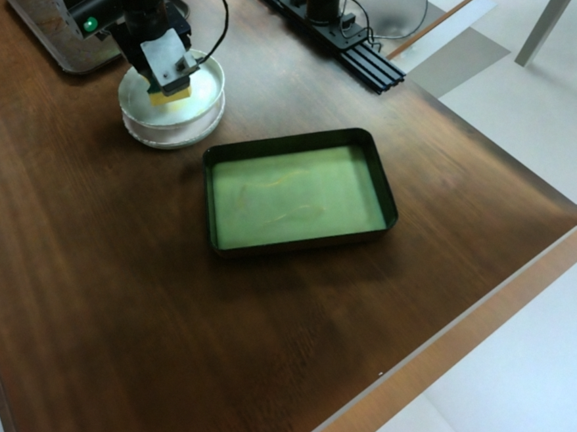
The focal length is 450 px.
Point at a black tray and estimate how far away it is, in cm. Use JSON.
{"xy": [296, 202], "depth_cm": 67.9}
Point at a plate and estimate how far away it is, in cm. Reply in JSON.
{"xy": [200, 138], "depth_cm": 75.4}
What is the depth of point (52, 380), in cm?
57.7
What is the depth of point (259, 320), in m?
0.596
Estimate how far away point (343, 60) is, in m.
0.843
